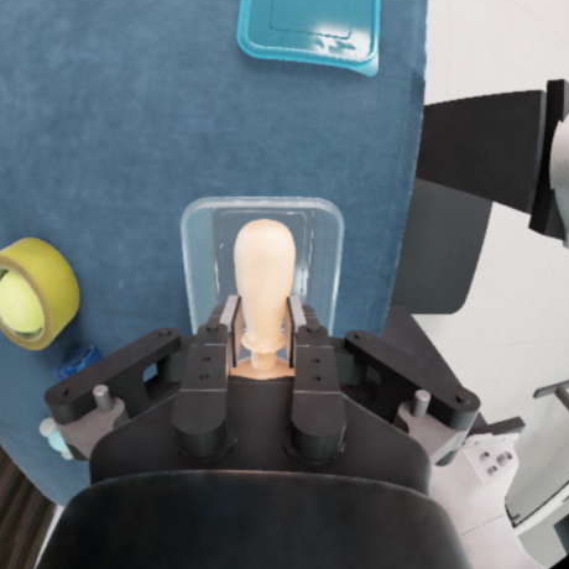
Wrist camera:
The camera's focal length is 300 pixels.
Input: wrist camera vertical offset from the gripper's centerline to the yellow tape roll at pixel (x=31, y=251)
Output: 2.6 cm up
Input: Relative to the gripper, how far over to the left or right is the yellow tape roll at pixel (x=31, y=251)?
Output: 21.7 cm to the left
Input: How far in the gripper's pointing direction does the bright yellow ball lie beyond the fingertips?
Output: about 4.7 cm
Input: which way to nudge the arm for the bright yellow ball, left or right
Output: left
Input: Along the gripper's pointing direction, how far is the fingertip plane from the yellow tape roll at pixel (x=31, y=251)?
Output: about 7.3 cm
